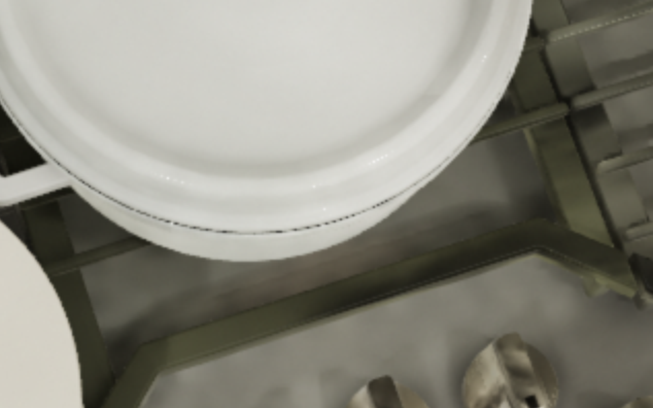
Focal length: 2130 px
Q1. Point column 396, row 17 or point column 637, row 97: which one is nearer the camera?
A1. Point column 396, row 17

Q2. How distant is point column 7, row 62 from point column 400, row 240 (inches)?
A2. 9.9 in

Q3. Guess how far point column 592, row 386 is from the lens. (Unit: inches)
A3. 40.2 in

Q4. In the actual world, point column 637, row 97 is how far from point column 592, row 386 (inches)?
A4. 6.2 in

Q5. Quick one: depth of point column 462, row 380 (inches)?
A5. 40.1 in

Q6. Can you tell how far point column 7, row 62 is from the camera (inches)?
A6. 34.5 in

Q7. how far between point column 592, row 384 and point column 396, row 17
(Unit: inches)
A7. 9.0 in

